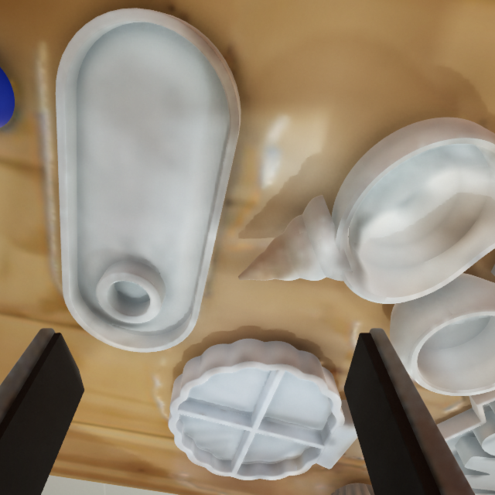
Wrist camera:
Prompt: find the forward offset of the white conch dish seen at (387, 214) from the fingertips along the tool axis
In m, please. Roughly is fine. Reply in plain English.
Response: Along where the gripper points, the separation between its tips and the white conch dish seen at (387, 214) is 0.06 m.

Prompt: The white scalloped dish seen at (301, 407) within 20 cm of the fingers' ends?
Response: yes

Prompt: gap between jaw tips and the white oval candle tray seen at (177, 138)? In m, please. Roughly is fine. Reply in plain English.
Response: Straight-line range from the fingertips to the white oval candle tray seen at (177, 138): 0.09 m.

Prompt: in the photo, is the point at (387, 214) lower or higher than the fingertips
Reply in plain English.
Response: The point at (387, 214) is higher in the photo.

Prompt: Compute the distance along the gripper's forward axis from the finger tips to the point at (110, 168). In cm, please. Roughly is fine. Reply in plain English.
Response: Measured along the approach axis, the fingertips are short of the point at (110, 168) by 7 cm.

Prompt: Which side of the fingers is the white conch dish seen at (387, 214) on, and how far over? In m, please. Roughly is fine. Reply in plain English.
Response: Taken left-right from the claw, the white conch dish seen at (387, 214) is located 0.07 m right.

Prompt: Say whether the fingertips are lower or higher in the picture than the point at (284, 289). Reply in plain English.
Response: The fingertips are lower in the picture.

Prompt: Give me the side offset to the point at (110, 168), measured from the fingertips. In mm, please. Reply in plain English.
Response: Centering the tool tip on the point at (110, 168) calls for a sideways translation of 47 mm left.

